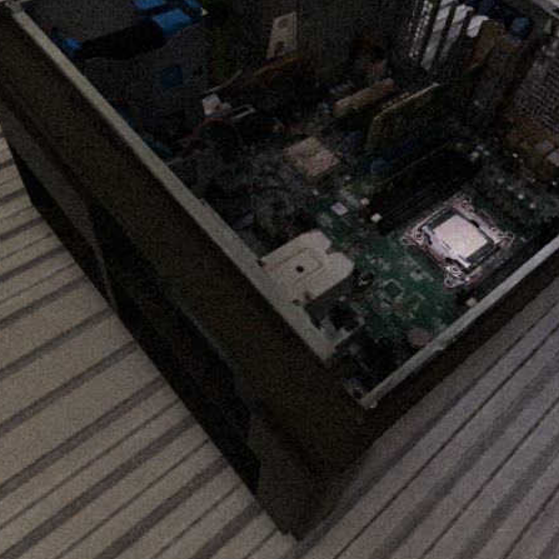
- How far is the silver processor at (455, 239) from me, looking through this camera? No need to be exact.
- 52 centimetres.
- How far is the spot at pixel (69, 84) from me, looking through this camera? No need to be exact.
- 39 centimetres.
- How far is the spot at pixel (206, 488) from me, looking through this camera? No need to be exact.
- 41 centimetres.
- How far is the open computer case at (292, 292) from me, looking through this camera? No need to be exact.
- 39 centimetres.
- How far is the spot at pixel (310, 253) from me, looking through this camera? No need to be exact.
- 41 centimetres.
